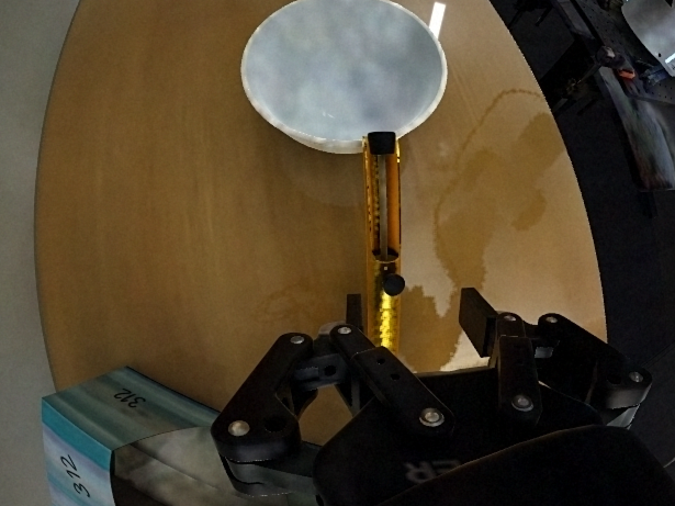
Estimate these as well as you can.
Prompt: What's the straight distance from the gold desoldering pump at (x=383, y=199) over to the spot at pixel (x=125, y=460)?
Response: 29.8 centimetres

Prompt: whether the bowl at (x=362, y=43) is farther from the viewer than the striped cardboard box at (x=111, y=425)
Response: yep

Prompt: Who's farther from the camera here, the gold desoldering pump at (x=383, y=199) or the spot at pixel (x=292, y=318)?
Response: the spot at pixel (x=292, y=318)

Prompt: The spot at pixel (x=204, y=222) — depth?
Response: 22.7 centimetres

Prompt: Please tell me whether the spot at pixel (x=357, y=267) or the spot at pixel (x=598, y=165) is farther from the camera.
Response: the spot at pixel (x=598, y=165)

